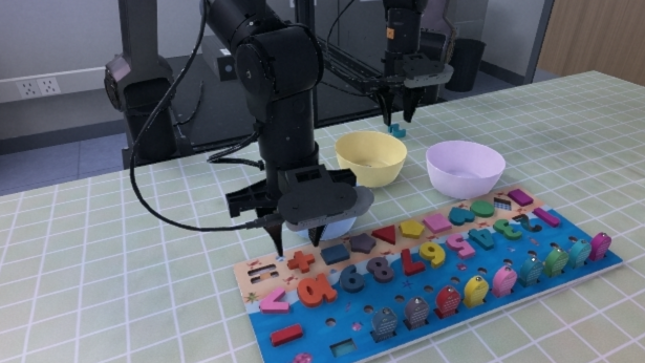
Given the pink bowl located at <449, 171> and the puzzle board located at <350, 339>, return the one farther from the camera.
pink bowl
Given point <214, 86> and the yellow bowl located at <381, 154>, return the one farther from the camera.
point <214, 86>
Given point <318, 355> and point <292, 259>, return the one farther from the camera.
point <292, 259>
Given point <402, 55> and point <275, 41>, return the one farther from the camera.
point <402, 55>
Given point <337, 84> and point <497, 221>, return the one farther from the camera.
point <337, 84>
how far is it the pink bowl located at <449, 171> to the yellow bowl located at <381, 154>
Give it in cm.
11.9
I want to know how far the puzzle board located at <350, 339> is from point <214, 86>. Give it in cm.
92.8
